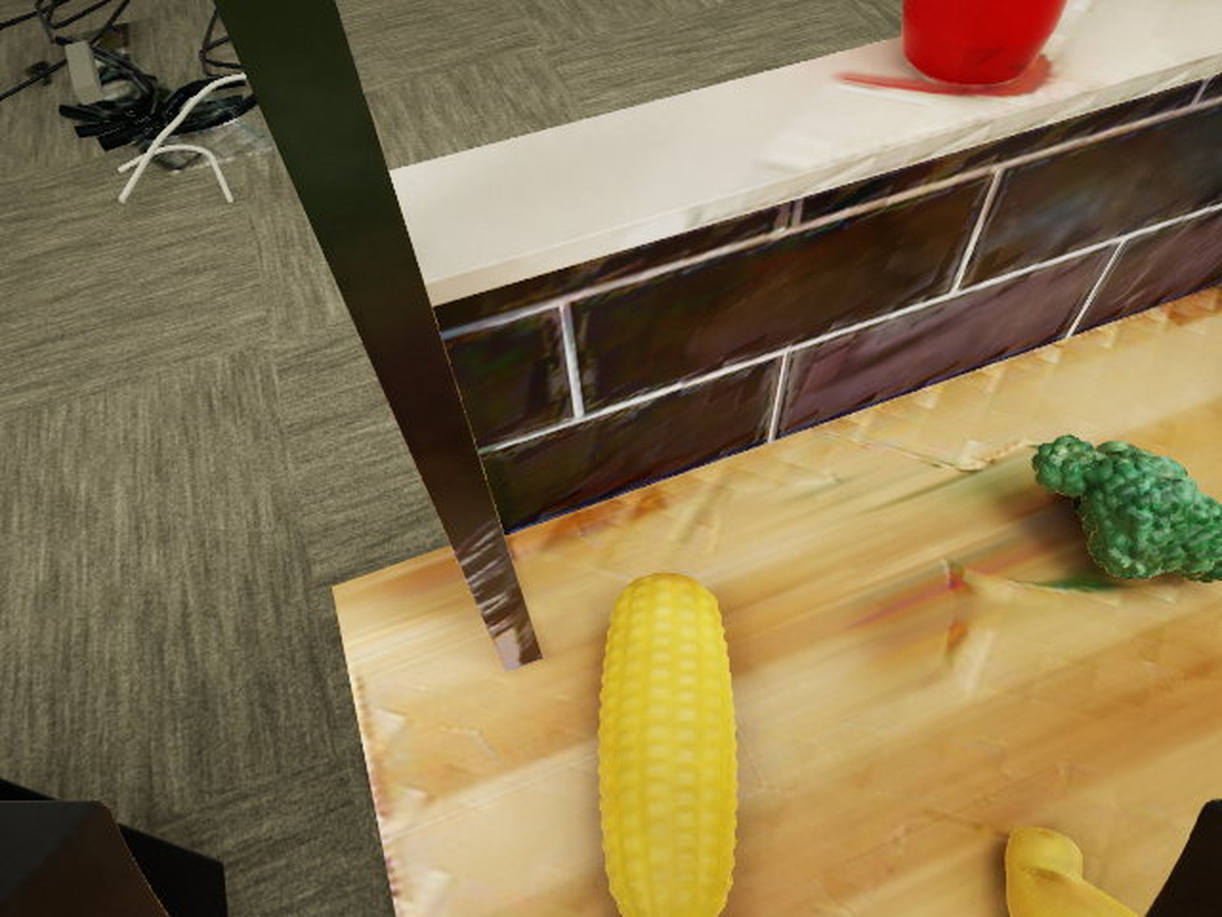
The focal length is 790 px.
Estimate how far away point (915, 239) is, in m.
0.226
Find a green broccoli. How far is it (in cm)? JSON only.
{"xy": [1156, 524], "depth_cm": 22.0}
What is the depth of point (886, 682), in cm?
23.1
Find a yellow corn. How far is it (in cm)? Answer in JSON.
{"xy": [684, 809], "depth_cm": 18.6}
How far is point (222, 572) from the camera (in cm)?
90.7
